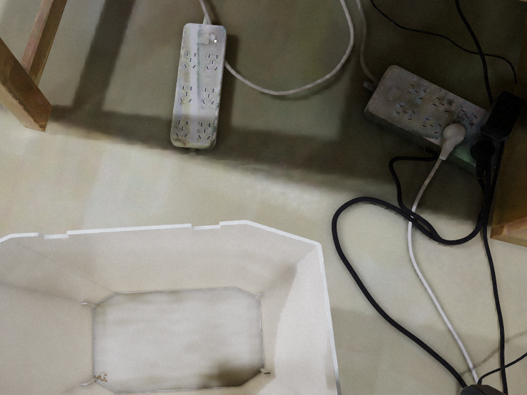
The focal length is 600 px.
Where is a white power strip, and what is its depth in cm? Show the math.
Position in the image: (412, 94)
Endpoints: (381, 79), (506, 142)
Span in the image = sqrt((506 - 381)**2 + (142 - 79)**2) = 140 px
Physical span ~ 21.6 cm
Depth = focal length * physical span / span in the image = 600 * 21.6 / 140 = 92.6 cm
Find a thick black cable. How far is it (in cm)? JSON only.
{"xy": [340, 251], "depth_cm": 91.8}
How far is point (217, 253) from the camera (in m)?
0.601
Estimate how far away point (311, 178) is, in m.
0.961
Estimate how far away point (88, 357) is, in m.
0.871
